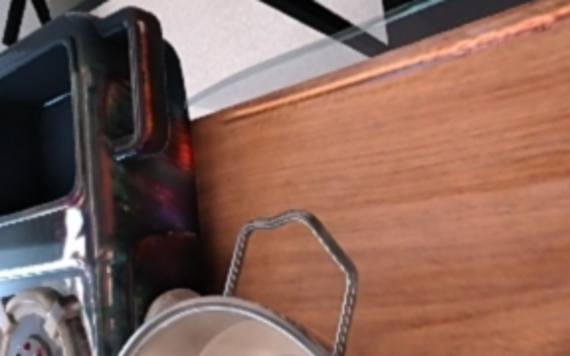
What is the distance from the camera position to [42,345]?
240 mm

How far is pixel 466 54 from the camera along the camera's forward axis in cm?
14.1

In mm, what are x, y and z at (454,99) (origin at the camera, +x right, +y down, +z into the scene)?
(64, -30, 144)

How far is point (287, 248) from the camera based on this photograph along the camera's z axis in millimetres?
200

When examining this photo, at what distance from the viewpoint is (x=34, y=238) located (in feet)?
0.826

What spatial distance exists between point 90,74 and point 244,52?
107.6 centimetres

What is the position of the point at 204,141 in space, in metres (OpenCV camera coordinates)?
(-0.035, -0.020, 0.242)

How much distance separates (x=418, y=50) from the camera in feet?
0.508

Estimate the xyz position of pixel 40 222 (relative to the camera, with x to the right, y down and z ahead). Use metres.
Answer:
(-0.107, 0.020, 0.248)

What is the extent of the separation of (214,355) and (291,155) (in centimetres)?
8.8

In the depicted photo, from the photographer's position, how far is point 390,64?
164 millimetres

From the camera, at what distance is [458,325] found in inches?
5.59

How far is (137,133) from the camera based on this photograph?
20.6cm

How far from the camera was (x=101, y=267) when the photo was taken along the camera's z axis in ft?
0.698
